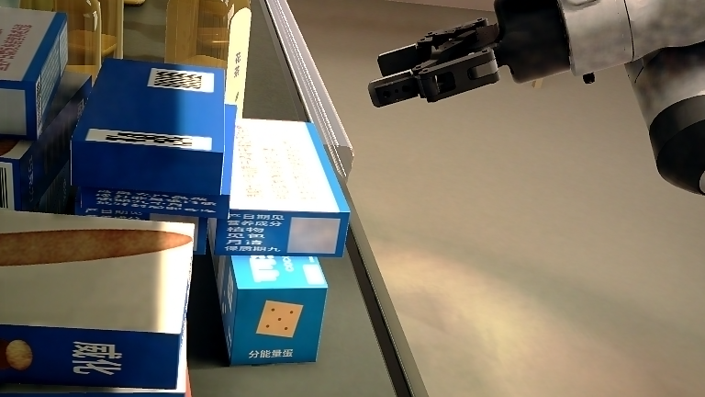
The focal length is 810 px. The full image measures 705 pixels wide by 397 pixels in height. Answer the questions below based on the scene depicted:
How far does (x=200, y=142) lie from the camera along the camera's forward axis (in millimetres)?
411

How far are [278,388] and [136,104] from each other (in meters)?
0.174

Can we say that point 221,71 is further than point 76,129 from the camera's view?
Yes

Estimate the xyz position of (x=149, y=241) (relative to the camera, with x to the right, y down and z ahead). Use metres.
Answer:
(-0.088, 0.018, 0.347)

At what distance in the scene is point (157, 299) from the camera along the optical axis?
1.020 feet

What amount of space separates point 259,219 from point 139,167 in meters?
0.074

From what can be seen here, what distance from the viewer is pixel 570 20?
0.623 meters

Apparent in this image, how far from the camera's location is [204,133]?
422 millimetres

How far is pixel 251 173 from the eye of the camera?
47.9 centimetres

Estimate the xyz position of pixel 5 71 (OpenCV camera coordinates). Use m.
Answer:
(-0.181, -0.066, 0.419)

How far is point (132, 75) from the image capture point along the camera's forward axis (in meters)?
0.482

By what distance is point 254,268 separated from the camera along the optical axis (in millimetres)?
443

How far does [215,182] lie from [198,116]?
4.9cm

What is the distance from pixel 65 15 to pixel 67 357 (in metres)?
0.298

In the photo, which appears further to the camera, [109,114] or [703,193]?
[703,193]

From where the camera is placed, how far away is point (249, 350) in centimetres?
44.5
